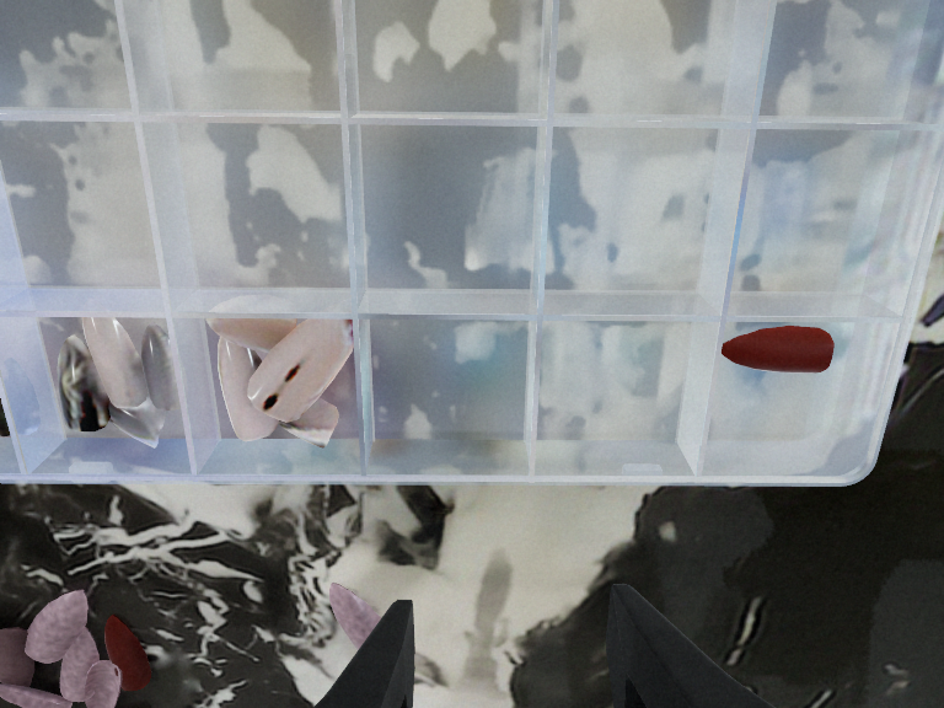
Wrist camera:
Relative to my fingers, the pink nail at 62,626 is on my left.
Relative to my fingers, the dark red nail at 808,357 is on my right.
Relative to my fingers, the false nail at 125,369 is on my left.
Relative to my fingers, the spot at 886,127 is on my right.
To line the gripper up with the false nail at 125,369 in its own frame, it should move 75 mm left and 32 mm up.
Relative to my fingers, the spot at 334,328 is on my left.
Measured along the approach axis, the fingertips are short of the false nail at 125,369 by 34 mm.
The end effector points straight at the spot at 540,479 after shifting 7 mm right and 14 mm up.
